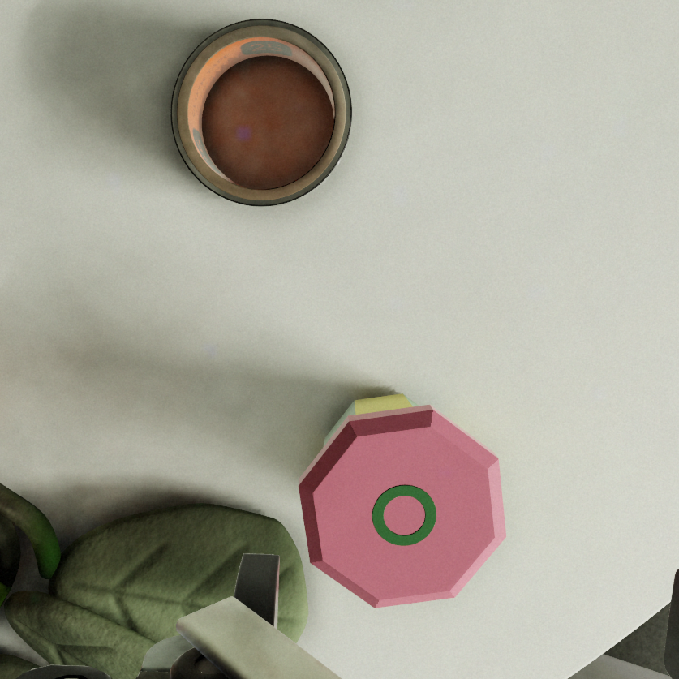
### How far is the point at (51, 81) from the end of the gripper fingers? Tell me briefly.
Estimated at 17.8 cm.

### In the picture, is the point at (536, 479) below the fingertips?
No.

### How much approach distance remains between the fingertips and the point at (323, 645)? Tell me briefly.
9.2 cm more.

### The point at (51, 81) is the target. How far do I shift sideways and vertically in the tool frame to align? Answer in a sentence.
The alignment correction needed for the point at (51, 81) in gripper coordinates is 10.4 cm to the left and 10.9 cm up.

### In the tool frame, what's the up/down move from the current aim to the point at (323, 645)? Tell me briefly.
Target offset 6.6 cm down.

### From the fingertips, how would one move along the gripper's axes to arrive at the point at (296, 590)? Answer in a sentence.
Shift 3.5 cm to the left, 4.1 cm down and 8.1 cm forward.

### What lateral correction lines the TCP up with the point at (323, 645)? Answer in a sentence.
I'd say 2.7 cm to the left.

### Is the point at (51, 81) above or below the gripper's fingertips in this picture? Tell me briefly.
The point at (51, 81) appears above the gripper's fingertips in the picture.

